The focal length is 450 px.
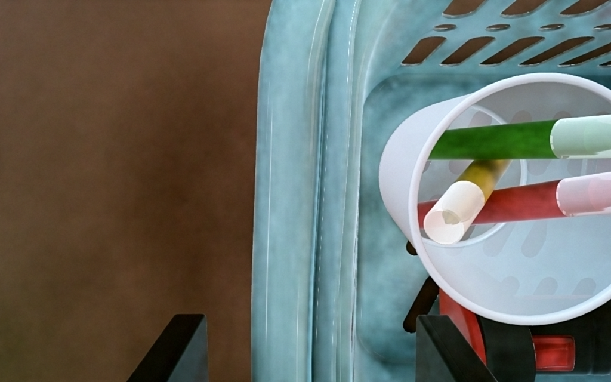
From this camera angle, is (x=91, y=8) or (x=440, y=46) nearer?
(x=440, y=46)

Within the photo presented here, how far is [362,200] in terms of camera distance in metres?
0.26

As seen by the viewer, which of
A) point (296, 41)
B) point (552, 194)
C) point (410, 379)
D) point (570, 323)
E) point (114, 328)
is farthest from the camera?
point (114, 328)

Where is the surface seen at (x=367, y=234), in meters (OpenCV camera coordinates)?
(0.035, 0.025, 0.261)

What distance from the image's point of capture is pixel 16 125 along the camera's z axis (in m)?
0.26

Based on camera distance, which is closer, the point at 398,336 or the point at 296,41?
the point at 296,41

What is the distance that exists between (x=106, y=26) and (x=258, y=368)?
0.762 feet

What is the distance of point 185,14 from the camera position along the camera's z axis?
9.87 inches

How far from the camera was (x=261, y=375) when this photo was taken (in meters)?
0.09

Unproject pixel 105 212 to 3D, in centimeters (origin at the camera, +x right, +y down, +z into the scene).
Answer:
(-11.8, 1.3, 26.7)

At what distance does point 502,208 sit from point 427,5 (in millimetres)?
98

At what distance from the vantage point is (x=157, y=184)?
0.865 feet

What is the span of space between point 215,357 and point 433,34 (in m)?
0.22

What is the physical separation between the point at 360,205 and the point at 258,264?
0.18m

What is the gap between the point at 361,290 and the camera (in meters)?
0.27

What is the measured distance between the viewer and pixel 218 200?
264 millimetres

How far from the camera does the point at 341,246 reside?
83 millimetres
